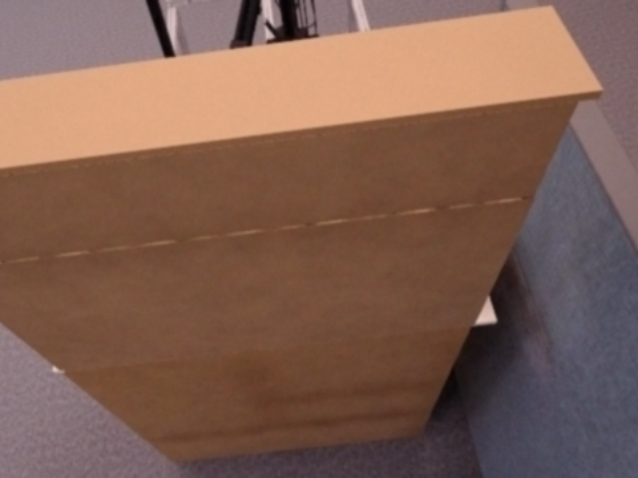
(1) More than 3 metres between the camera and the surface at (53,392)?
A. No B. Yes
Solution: A
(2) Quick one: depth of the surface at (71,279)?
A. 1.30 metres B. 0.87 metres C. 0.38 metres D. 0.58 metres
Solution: D
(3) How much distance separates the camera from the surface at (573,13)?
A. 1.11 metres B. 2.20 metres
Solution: B
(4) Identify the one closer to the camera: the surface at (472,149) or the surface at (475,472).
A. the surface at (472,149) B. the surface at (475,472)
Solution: A
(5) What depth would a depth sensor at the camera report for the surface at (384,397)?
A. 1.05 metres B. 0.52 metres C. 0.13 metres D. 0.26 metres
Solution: A
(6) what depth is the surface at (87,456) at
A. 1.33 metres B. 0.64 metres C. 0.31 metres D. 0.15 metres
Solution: A
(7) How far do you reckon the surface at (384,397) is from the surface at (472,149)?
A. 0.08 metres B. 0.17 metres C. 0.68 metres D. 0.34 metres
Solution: C
